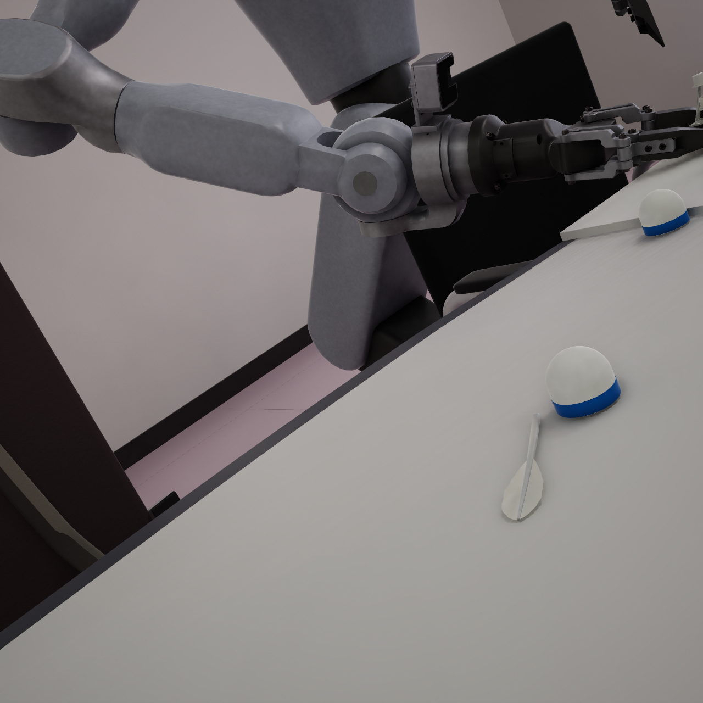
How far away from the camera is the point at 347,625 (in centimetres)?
26.2

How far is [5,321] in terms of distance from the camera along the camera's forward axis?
0.600m

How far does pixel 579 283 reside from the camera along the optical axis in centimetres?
47.3

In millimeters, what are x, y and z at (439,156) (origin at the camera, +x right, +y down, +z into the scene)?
(75, -166, 700)

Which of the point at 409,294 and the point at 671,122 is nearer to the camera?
the point at 671,122

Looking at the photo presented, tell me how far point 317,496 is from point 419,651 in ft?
0.444

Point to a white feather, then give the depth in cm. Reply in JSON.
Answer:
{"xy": [522, 503], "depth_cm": 27.8}

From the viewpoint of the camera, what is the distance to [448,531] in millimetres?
287

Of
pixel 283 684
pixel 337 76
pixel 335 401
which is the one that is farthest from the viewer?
pixel 337 76

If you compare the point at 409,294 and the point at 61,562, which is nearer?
the point at 61,562

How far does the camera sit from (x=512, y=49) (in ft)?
3.568

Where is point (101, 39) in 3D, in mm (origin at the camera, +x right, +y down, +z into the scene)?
(-270, -337, 887)

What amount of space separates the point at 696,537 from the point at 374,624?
99mm

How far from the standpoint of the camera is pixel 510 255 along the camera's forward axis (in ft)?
3.479

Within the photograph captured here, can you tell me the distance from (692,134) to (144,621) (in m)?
0.507

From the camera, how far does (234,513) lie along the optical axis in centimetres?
38.8

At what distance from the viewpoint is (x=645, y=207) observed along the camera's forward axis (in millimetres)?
486

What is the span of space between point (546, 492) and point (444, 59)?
50.0 centimetres
